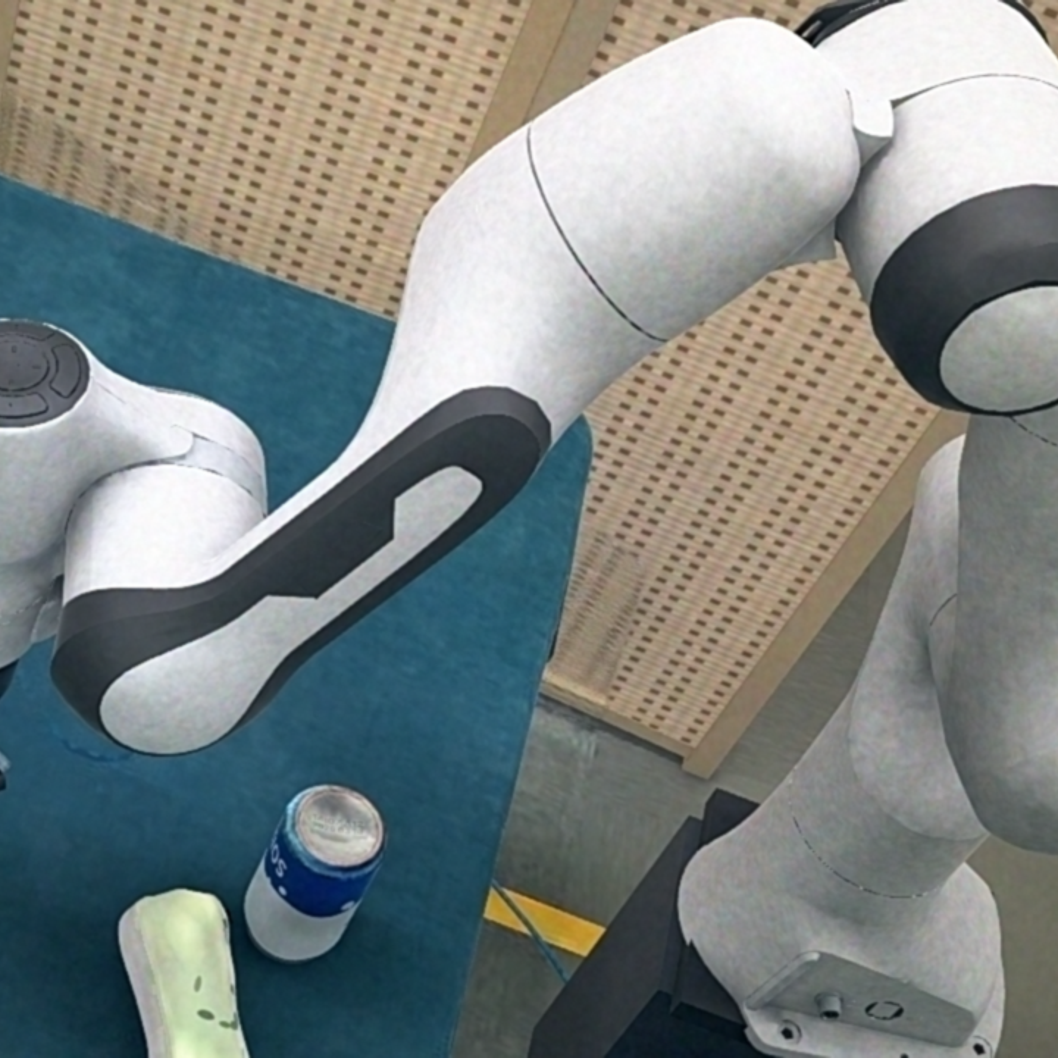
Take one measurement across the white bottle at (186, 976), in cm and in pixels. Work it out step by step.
Physical size ≈ 5.9 cm
Edge pixels: (130, 983), (233, 971)
Size in the image = √((233 - 130)² + (983 - 971)²) = 104 px
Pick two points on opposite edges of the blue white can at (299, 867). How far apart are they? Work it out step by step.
Physical size ≈ 6.3 cm
Edge pixels: (266, 851), (361, 899)
Size in the image = √((361 - 266)² + (899 - 851)²) = 106 px
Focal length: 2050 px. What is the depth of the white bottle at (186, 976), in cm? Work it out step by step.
Depth = focal length · physical size / size in the image = 2050 · 5.9 / 104 = 116.3 cm
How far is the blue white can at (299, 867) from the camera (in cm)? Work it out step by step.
Depth = focal length · physical size / size in the image = 2050 · 6.3 / 106 = 121.8 cm
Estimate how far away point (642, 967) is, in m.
1.365
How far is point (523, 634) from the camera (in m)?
1.459
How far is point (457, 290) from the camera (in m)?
0.841
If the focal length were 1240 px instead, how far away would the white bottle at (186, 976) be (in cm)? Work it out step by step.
Depth = focal length · physical size / size in the image = 1240 · 5.9 / 104 = 70.3 cm
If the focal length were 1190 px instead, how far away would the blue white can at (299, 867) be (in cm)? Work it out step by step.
Depth = focal length · physical size / size in the image = 1190 · 6.3 / 106 = 70.7 cm
